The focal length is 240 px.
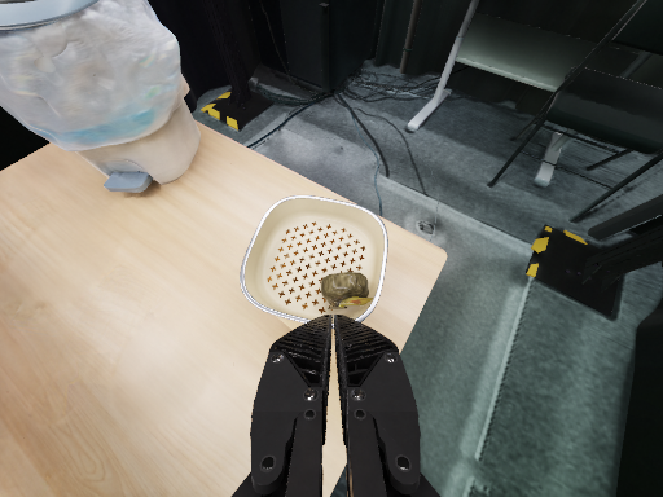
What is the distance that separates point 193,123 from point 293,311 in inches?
18.20

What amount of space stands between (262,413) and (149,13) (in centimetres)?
49.8

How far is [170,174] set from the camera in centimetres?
44.6

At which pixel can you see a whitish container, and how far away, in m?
[118,55], 0.298 m

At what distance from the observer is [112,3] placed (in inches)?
11.28

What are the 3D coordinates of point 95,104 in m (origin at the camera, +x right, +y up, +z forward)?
(-0.302, 0.184, 0.309)

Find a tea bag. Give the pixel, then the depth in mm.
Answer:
[343,285], 219 mm

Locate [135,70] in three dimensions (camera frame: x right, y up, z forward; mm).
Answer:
(-258, 234, 319)

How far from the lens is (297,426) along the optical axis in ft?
0.244

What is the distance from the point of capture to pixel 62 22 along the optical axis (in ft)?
0.834

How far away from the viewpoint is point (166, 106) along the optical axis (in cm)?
36.9

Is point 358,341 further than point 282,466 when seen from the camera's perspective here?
Yes

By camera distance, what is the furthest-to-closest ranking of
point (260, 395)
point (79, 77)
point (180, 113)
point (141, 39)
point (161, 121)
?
point (180, 113) > point (161, 121) > point (141, 39) > point (79, 77) > point (260, 395)

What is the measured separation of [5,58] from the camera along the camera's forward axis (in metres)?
0.251

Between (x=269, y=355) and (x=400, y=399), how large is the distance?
0.056 meters

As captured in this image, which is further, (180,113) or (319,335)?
(180,113)

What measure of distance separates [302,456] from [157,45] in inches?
18.56

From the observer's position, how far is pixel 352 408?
80 millimetres

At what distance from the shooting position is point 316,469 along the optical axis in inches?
2.49
